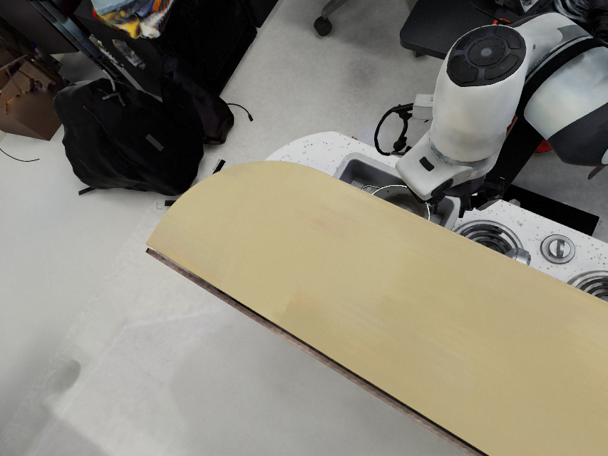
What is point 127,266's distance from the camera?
5.071 feet

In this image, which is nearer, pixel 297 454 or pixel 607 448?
pixel 607 448

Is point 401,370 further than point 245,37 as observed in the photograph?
No

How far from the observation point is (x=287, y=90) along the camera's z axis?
1.626 meters

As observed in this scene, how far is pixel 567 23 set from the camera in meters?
0.449

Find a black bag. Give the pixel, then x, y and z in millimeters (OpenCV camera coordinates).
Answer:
[203,104], at (-349, -428, 1445)

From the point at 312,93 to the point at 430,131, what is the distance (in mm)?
1145

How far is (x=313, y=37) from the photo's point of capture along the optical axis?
167.2 cm

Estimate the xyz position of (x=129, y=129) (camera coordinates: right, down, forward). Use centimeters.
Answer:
(-56.8, -32.1, 134.5)

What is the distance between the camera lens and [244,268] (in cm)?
41.3

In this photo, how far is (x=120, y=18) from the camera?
48.42 inches

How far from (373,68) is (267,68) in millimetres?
415

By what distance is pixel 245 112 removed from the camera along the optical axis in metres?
1.634

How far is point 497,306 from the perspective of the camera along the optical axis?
363 millimetres

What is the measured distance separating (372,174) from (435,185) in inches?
14.77

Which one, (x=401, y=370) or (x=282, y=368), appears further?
(x=282, y=368)

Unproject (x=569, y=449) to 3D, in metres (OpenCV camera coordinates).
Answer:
(0.200, 0.167, 0.327)

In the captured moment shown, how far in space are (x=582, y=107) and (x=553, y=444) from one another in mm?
305

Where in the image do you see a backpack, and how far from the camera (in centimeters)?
[107,135], 130.6 centimeters
